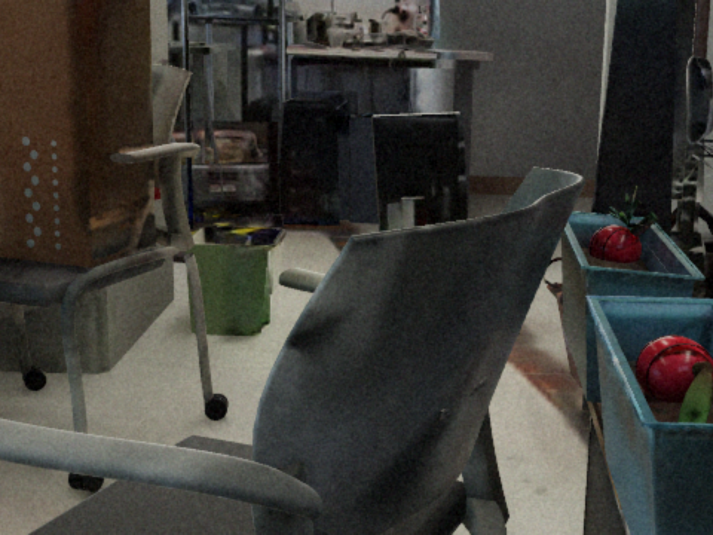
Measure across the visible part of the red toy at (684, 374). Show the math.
Actual span ~ 4.4 cm
Opposite edges: (661, 401), (706, 350)
Apparent span = sqrt((706 - 661)**2 + (401 - 350)**2) = 68 px
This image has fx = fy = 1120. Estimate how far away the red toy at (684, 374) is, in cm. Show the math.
Depth = focal length * actual span / apparent span = 1120 * 4.4 / 68 = 72.5 cm
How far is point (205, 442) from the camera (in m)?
1.279
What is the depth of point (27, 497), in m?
2.163
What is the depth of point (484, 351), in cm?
88.5
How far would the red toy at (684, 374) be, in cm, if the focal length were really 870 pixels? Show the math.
Depth = focal length * actual span / apparent span = 870 * 4.4 / 68 = 56.3 cm
